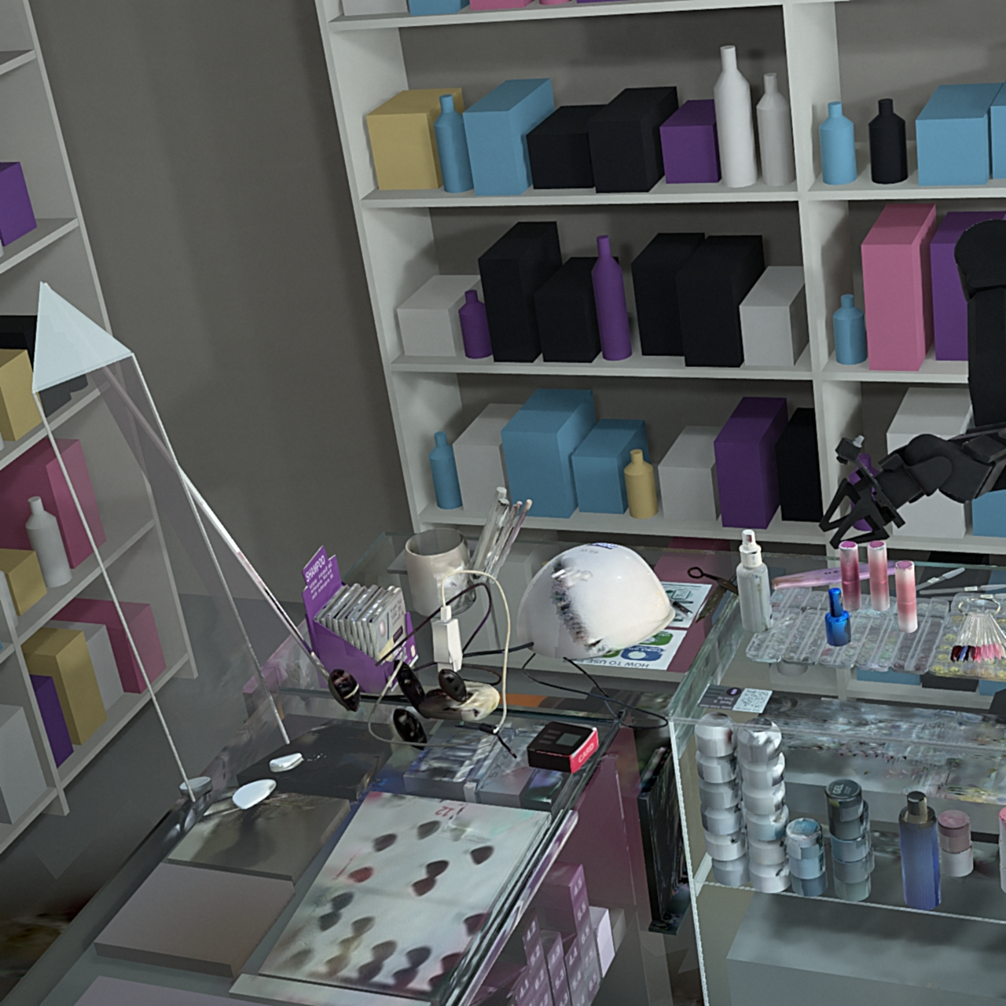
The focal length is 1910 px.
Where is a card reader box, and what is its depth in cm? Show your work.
Location: (555, 752)
Edge pixels: (530, 742), (593, 752)
Span in the image = √((593 − 530)² + (752 − 742)²) = 64 px
Real span ≈ 8.1 cm
Depth = focal length × real span ÷ span in the image = 1910 × 8.1 ÷ 64 = 241.7 cm
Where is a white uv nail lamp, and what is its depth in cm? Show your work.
Location: (582, 607)
Edge pixels: (517, 636), (653, 573)
Span in the image = √((653 − 517)² + (636 − 573)²) = 150 px
Real span ≈ 21.3 cm
Depth = focal length × real span ÷ span in the image = 1910 × 21.3 ÷ 150 = 271.2 cm
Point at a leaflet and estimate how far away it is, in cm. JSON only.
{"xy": [664, 641], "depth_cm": 266.0}
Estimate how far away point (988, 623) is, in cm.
255.9
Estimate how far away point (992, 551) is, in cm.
400.2
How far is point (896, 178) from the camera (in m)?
3.750
